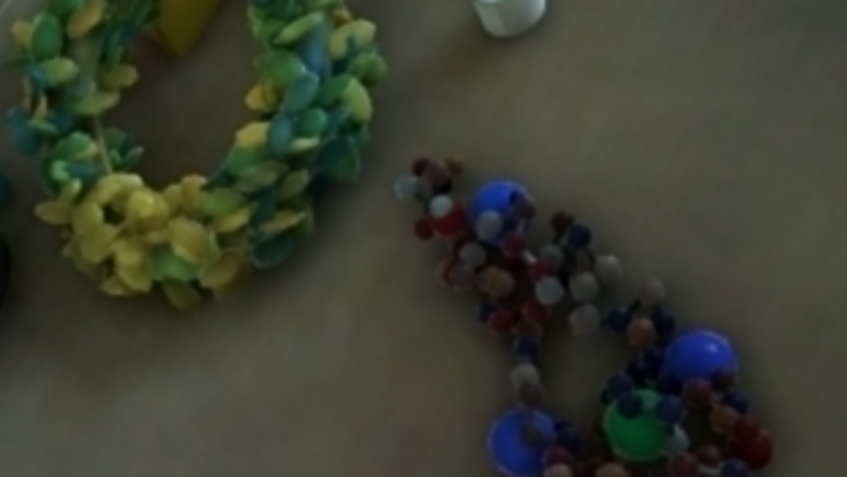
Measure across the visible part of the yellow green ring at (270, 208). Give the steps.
True size: about 16.0 cm
Edges: (16, 149), (370, 24)
Apparent size = sqrt((370 - 16)^2 + (149 - 24)^2) = 375 px
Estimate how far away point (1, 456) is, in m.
0.512
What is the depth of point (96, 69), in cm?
55.5
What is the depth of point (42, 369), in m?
0.529
